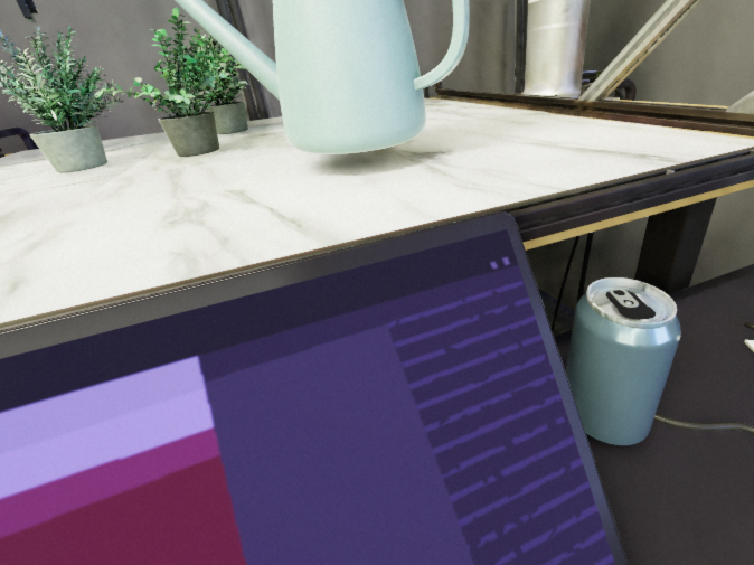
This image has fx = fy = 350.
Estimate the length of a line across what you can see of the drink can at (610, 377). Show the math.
Real size ≈ 12.7 cm
Opposite edges: (591, 436), (641, 282)
Size in pixels = √((641 − 591)² + (436 − 282)²) = 162 px
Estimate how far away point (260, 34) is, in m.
0.825
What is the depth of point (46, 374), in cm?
13.9
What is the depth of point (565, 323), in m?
1.202
